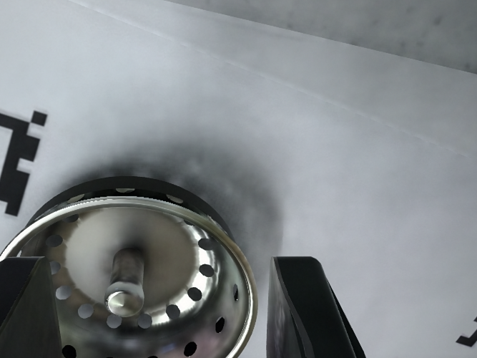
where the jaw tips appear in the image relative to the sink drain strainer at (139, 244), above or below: below
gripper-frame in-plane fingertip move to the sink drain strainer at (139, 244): left by 0.016 metres, then down by 0.039 metres
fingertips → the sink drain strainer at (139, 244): 0.093 metres
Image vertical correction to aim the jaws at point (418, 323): down
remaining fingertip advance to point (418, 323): 0.098 metres
